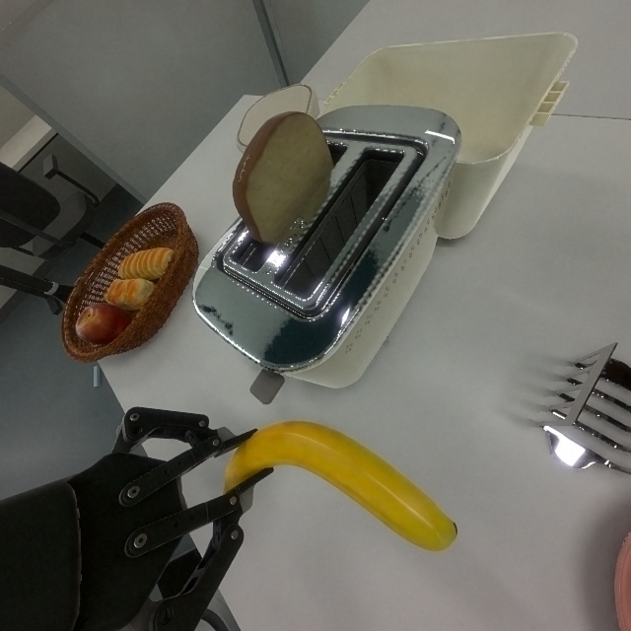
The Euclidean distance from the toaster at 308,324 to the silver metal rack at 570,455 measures 283mm.
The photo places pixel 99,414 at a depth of 1454mm.
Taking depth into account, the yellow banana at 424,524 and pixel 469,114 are 485mm apart.
